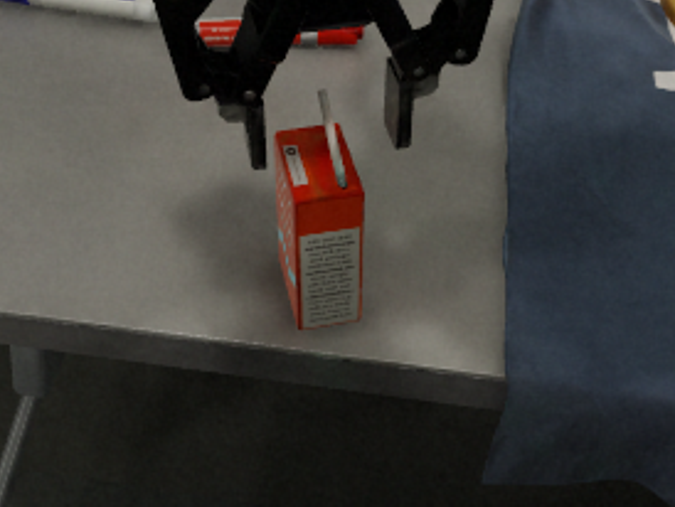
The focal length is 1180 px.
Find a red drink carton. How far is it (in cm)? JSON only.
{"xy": [309, 193], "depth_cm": 51.4}
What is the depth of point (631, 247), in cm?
60.2
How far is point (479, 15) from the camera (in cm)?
47.8
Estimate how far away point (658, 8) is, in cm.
76.9
